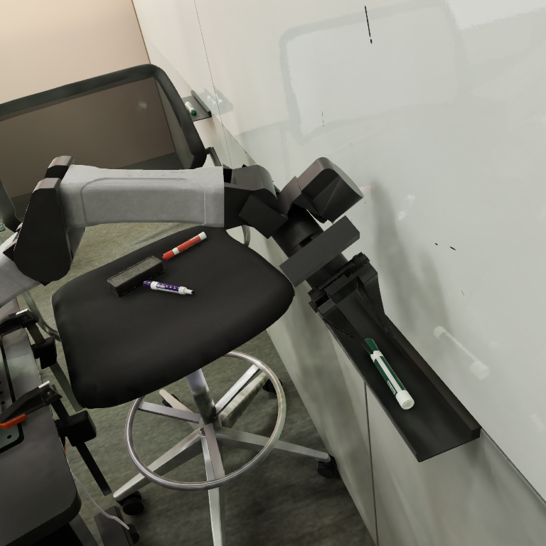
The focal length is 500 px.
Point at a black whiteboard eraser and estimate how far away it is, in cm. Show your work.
Pixel: (123, 284)
Edges: (110, 290), (161, 262)
Apparent size = sqrt((161 - 110)^2 + (290 - 262)^2) = 58 px
True size ≈ 13.2 cm
Depth = focal length * true size / apparent size = 500 * 13.2 / 58 = 113.8 cm
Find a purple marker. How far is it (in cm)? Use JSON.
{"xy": [161, 286], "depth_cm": 111.9}
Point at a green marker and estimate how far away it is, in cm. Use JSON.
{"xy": [409, 402], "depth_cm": 61.3}
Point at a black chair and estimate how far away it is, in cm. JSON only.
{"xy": [230, 279], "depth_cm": 110.9}
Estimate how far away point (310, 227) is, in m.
0.615
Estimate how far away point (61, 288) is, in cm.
119.4
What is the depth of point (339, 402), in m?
1.207
